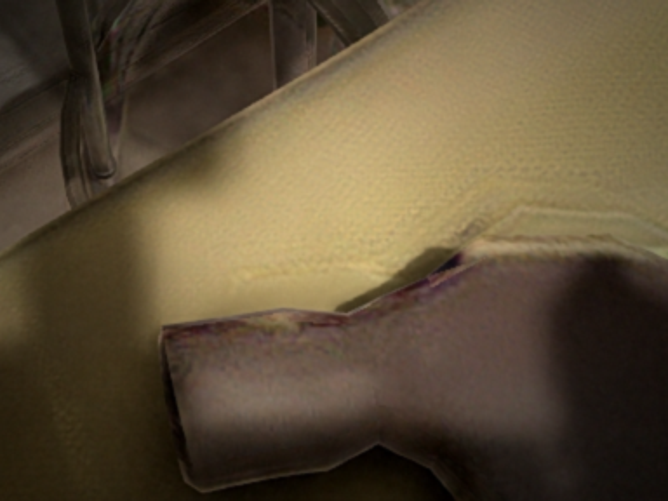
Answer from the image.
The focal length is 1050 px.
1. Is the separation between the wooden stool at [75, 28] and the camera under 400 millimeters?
No
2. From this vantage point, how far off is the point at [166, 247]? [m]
It's about 0.176 meters away.
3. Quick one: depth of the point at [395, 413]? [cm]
Depth: 14.4 centimeters.
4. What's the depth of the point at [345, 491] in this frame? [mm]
I'd estimate 163 millimeters.
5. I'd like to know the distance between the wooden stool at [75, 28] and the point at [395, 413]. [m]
They're about 0.632 meters apart.
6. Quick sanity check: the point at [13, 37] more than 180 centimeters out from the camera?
No
